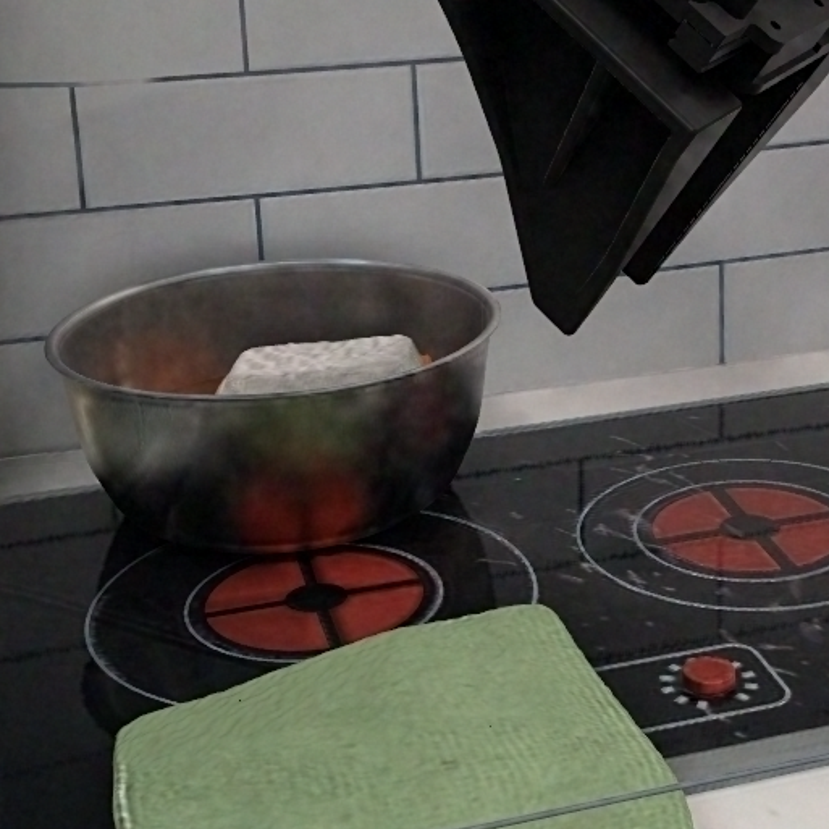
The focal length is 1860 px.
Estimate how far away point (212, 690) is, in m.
0.42
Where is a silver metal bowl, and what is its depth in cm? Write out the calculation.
Position in the image: (291, 441)
Edge pixels: (72, 420), (483, 391)
Size in the image = √((483 - 72)² + (420 - 391)²) = 412 px
True size ≈ 10.4 cm
Depth = focal length · true size / size in the image = 1860 · 10.4 / 412 = 47.0 cm
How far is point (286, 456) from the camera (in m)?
0.46
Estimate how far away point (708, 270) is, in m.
0.62
